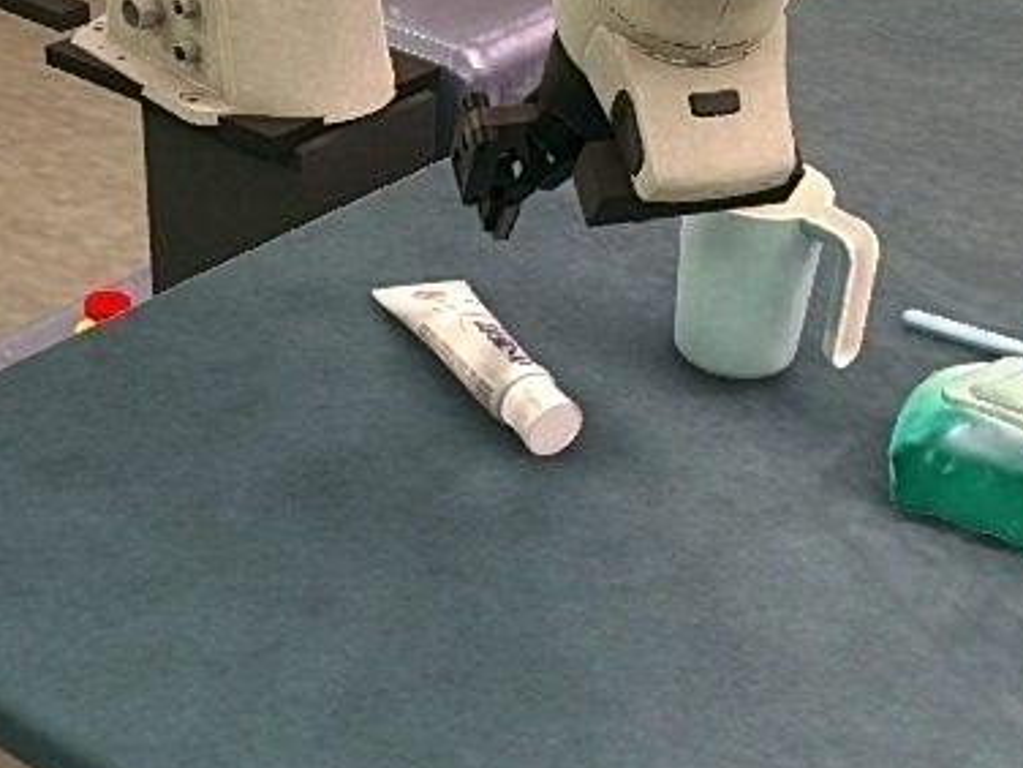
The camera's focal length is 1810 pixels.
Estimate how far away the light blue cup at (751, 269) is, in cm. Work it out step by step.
Real size ≈ 10.3 cm
Edge pixels: (680, 265), (872, 277)
Apparent size = √((872 − 680)² + (277 − 265)²) = 192 px
Depth = focal length × real size / apparent size = 1810 × 10.3 / 192 = 97.1 cm
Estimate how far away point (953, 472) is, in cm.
88.0
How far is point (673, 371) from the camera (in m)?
0.987
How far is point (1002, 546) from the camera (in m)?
0.886
